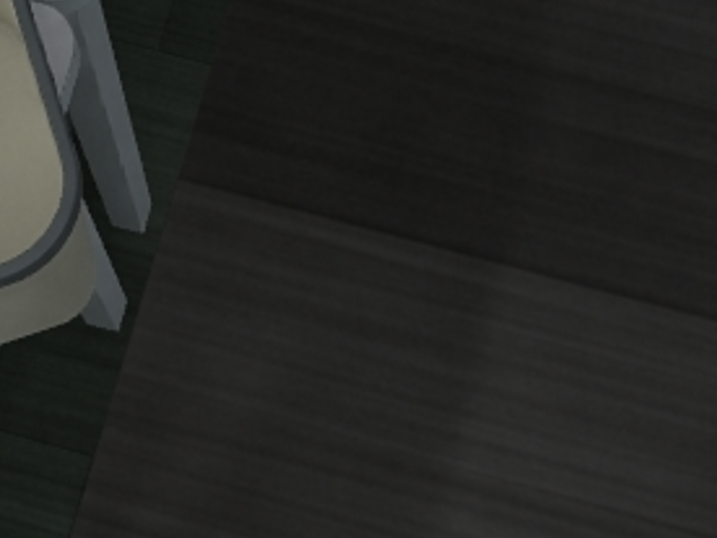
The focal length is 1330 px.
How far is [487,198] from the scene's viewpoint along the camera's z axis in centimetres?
162.5

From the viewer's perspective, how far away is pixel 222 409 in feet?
5.05

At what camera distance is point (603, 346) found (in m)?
1.59

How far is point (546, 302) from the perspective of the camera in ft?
5.25

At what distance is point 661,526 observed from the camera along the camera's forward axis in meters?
1.55

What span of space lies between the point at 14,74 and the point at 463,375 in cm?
85.3

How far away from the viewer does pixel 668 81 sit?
1.68m

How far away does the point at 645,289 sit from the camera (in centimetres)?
161.4

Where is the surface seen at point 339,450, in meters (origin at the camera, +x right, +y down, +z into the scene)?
(-0.023, 0.211, 1.540)

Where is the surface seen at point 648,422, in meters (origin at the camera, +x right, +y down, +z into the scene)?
(0.333, 0.178, 1.577)

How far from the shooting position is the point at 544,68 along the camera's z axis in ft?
5.48

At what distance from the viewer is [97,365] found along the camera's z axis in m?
1.54

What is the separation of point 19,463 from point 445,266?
1.813 ft

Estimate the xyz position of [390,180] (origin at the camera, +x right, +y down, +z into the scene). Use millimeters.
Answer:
(38, -106, 1621)
